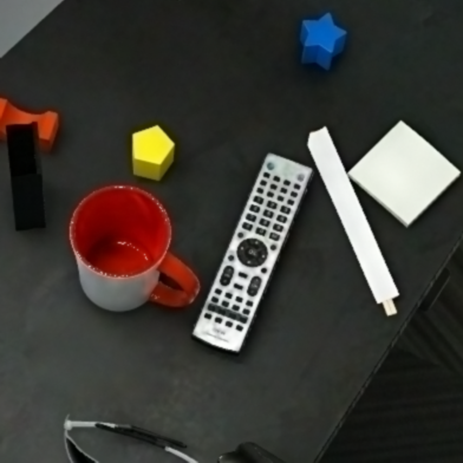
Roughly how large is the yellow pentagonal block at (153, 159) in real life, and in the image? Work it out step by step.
Actual size ≈ 5.2 cm
Edges: (153, 126), (153, 179)
Apparent size = 179 − 126 = 53 px
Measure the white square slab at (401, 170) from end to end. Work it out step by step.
Actual size ≈ 7.9 cm
Edges: (375, 145), (432, 201)
Apparent size = √((432 − 375)² + (201 − 145)²) = 80 px
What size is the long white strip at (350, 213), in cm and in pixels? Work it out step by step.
Actual size ≈ 20.1 cm
Edges: (314, 131), (395, 313)
Apparent size = √((395 − 314)² + (313 − 131)²) = 199 px
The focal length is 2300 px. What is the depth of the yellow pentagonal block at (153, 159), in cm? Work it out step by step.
Depth = focal length × actual size / apparent size = 2300 × 5.2 / 53 = 225.7 cm
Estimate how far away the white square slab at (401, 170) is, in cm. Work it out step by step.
Depth = focal length × actual size / apparent size = 2300 × 7.9 / 80 = 227.1 cm
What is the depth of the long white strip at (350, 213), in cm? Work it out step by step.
Depth = focal length × actual size / apparent size = 2300 × 20.1 / 199 = 232.3 cm
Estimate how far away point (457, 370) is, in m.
3.037
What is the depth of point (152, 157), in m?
2.172
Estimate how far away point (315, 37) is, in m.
2.239
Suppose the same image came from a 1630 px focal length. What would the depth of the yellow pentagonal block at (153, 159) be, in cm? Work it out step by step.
Depth = focal length × actual size / apparent size = 1630 × 5.2 / 53 = 159.9 cm
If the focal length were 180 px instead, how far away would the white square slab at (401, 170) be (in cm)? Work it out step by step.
Depth = focal length × actual size / apparent size = 180 × 7.9 / 80 = 17.8 cm
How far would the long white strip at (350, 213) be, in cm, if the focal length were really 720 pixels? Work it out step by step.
Depth = focal length × actual size / apparent size = 720 × 20.1 / 199 = 72.7 cm
